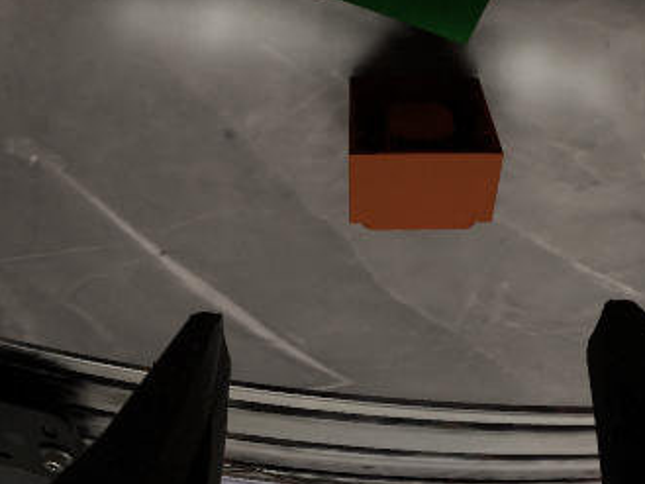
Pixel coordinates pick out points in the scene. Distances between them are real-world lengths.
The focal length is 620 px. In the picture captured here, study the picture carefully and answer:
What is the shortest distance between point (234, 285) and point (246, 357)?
41 mm

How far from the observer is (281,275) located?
0.196 meters

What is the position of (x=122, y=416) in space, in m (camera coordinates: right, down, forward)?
(-0.025, 0.022, 0.073)

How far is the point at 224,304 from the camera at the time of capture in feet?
0.681

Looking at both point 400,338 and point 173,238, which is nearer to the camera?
point 173,238

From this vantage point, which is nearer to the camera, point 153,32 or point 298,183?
point 153,32

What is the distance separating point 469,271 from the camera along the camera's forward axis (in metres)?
0.192

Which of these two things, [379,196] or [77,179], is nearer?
[379,196]

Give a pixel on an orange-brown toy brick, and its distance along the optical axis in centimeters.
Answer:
(440, 144), 13.0 centimeters

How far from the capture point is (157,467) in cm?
6.5

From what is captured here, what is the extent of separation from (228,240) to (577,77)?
0.360 ft

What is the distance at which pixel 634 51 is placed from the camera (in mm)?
136

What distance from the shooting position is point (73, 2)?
0.437 ft

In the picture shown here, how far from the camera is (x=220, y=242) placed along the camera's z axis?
18.7 cm

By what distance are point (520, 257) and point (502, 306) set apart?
24mm

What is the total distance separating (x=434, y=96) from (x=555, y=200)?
5.3cm

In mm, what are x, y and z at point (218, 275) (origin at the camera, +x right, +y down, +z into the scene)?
(-33, 11, 197)

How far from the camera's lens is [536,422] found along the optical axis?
255 millimetres
